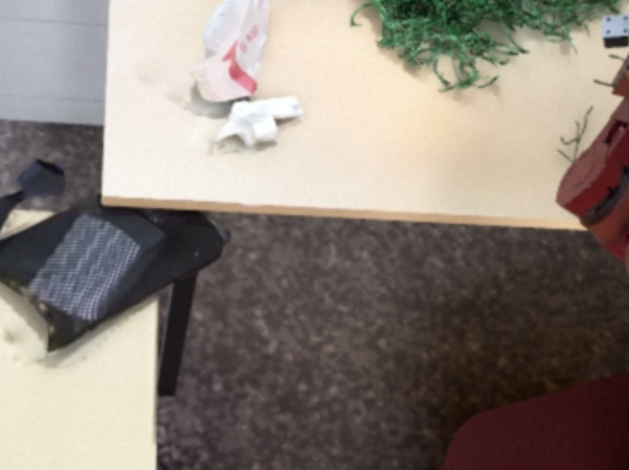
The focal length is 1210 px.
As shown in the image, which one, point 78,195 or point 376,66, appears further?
point 78,195

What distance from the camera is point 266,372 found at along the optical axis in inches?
77.21

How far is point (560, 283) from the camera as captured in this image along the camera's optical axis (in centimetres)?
214.8

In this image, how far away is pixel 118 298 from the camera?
114.0cm

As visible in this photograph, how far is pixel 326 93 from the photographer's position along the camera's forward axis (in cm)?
126.8

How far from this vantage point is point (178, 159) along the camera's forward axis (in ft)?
3.922

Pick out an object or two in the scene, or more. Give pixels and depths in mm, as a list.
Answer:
- black bag (69, 291): 1124 mm
- crumpled white wrapper (249, 126): 1199 mm

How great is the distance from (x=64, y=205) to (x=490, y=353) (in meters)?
0.766

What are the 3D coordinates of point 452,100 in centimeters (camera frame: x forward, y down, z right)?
(129.3, -14.3, 14.7)

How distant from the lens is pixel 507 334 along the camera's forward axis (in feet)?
6.811

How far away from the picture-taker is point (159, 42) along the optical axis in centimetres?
126.4

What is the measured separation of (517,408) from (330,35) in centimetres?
68.9

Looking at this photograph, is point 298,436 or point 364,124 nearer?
point 364,124

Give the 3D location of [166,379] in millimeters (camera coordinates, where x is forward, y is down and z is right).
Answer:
(1852, 223, -228)

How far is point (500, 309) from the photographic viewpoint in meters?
2.100

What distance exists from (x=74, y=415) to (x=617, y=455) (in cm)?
91.8

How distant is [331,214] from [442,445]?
2.782 ft

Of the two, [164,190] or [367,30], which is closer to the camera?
[164,190]
